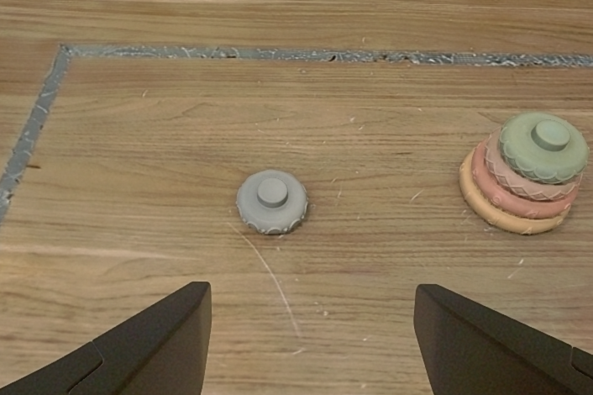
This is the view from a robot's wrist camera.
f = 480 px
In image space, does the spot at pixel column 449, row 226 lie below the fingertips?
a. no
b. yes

a. no

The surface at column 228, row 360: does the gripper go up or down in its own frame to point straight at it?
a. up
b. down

b. down

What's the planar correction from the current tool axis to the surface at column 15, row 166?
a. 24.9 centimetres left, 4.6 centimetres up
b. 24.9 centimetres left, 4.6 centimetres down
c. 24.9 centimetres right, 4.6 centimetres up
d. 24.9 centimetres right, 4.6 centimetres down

b. 24.9 centimetres left, 4.6 centimetres down

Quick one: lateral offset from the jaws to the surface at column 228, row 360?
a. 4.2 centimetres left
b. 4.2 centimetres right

a. 4.2 centimetres left

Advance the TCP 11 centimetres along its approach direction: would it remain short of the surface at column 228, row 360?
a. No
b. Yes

b. Yes

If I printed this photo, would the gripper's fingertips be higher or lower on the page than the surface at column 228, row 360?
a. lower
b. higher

b. higher

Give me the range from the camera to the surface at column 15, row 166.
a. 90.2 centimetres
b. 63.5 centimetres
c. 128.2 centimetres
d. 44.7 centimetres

d. 44.7 centimetres

